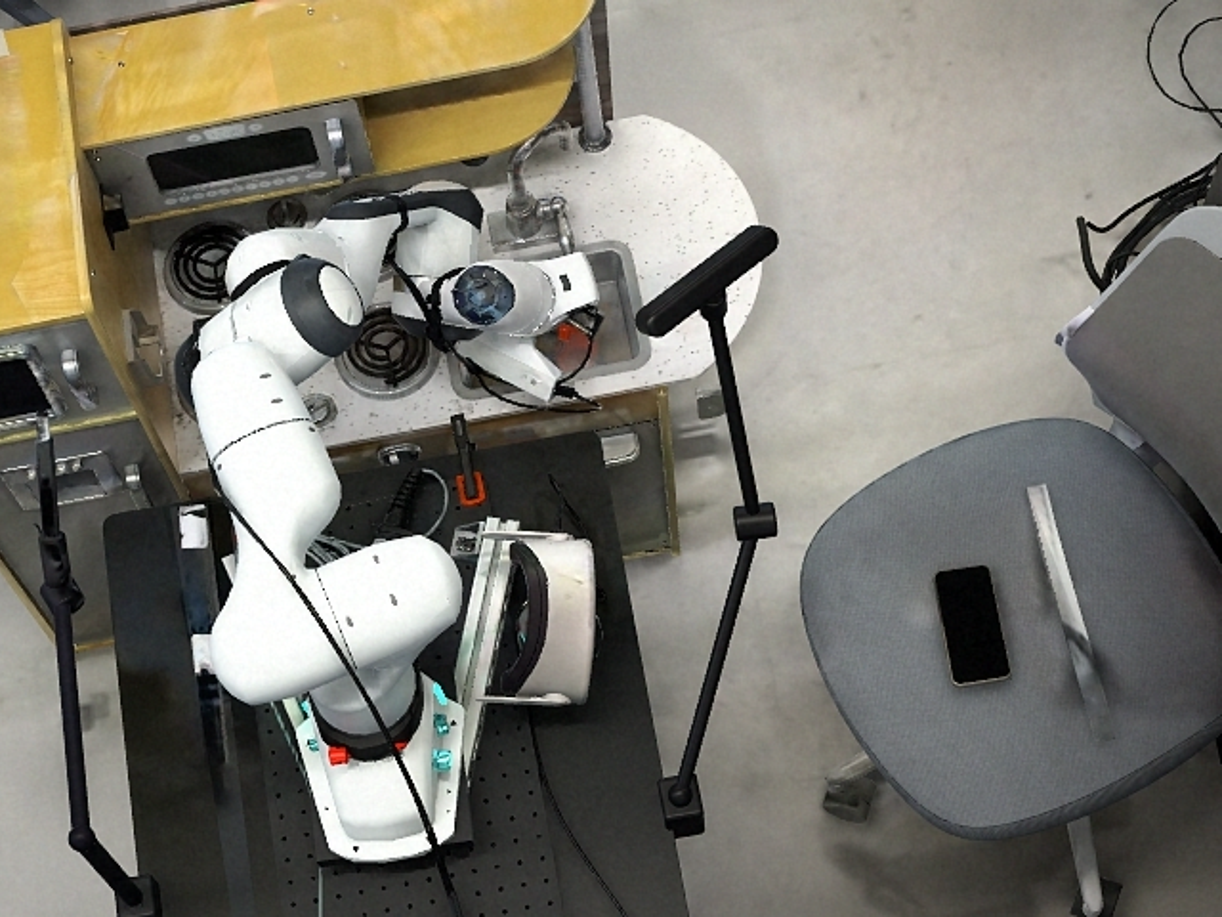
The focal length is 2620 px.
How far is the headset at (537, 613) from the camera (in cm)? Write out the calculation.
Physical span ≈ 19.2 cm
Endpoints: (534, 704), (540, 533)
Apparent span = √((540 - 534)² + (704 - 533)²) = 171 px
Distance = focal length × physical span / apparent span = 2620 × 19.2 / 171 = 294.2 cm
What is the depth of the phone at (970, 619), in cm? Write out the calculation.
Physical span ≈ 14.8 cm
Endpoints: (961, 567), (982, 683)
Apparent span = √((982 - 961)² + (683 - 567)²) = 118 px
Distance = focal length × physical span / apparent span = 2620 × 14.8 / 118 = 328.6 cm
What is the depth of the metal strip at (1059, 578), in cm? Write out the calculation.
Physical span ≈ 33.3 cm
Endpoints: (1034, 485), (1105, 740)
Apparent span = √((1105 - 1034)² + (740 - 485)²) = 265 px
Distance = focal length × physical span / apparent span = 2620 × 33.3 / 265 = 329.2 cm
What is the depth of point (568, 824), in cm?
288.0
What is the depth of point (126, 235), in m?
3.192
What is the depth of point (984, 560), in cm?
321.1
